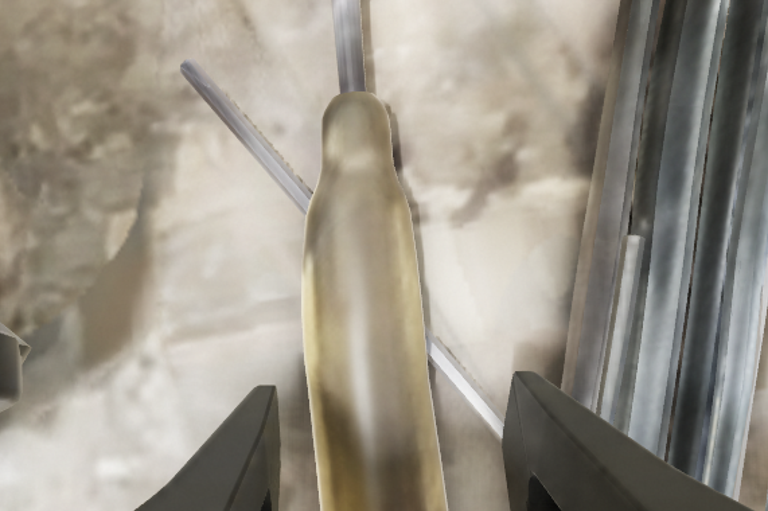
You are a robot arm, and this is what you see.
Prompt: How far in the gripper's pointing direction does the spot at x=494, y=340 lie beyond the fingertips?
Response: 2.0 cm

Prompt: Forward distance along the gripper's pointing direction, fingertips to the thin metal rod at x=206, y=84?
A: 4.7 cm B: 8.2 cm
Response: A

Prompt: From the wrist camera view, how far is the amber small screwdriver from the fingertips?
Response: 1.7 cm

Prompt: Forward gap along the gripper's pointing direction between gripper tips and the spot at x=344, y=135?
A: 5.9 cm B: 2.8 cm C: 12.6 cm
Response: B

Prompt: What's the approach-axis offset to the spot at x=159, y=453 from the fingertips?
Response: 1.6 cm

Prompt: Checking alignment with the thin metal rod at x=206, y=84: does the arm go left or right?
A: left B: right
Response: A

